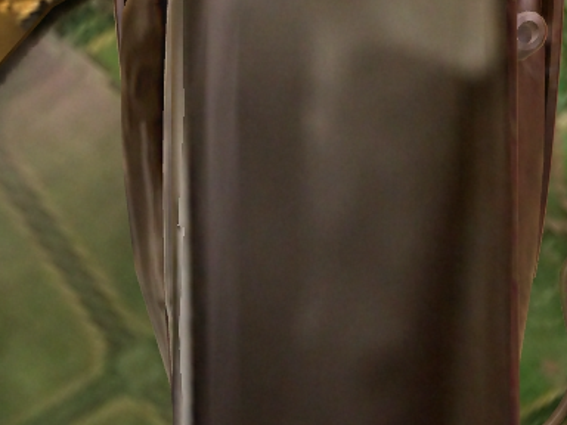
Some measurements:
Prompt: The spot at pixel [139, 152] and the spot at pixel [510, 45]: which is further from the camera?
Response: the spot at pixel [139, 152]

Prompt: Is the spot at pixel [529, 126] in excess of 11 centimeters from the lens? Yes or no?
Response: yes

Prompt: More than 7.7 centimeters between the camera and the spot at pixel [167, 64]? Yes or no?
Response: yes

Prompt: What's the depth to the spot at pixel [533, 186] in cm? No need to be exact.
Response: 15 centimeters

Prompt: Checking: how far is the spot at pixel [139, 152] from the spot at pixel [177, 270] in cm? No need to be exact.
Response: 10 centimeters

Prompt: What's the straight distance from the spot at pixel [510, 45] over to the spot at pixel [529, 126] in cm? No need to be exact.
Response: 10 centimeters

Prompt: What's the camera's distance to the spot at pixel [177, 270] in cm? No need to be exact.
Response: 5 centimeters

